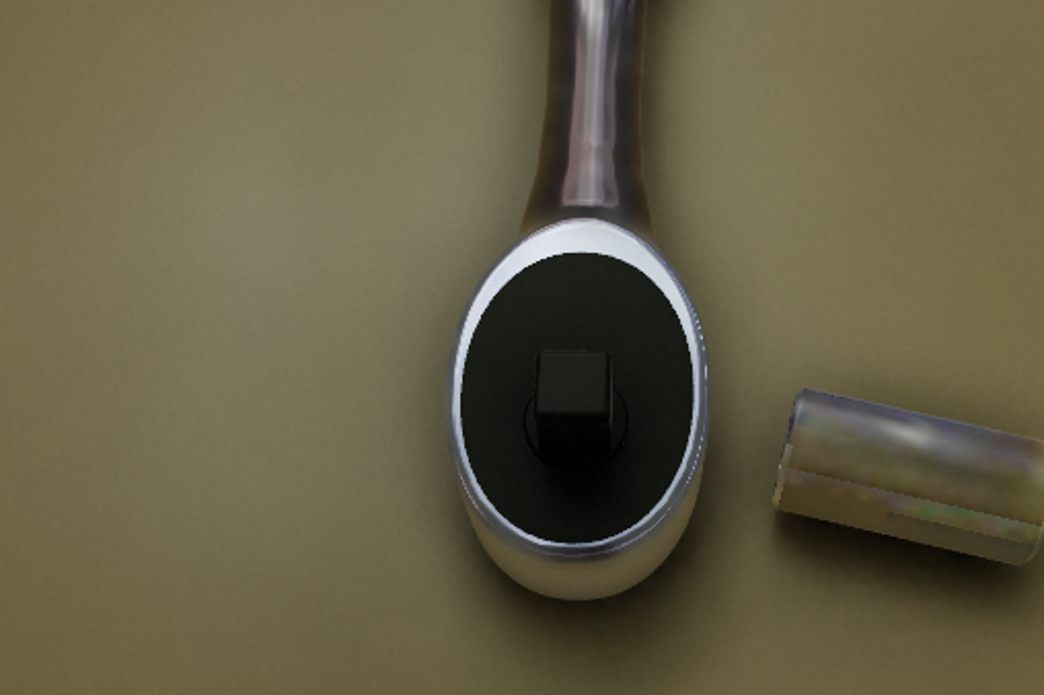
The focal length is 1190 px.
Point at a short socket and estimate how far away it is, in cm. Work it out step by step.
Position in the image: (966, 488)
Endpoints: (904, 538), (931, 415)
Apparent size = √((931 − 904)² + (538 − 415)²) = 126 px
Physical size ≈ 1.1 cm
Distance from the camera = focal length × physical size / apparent size = 1190 × 1.1 / 126 = 10.4 cm
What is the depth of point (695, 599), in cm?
11.1
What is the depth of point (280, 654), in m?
0.108
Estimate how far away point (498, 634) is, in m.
0.109
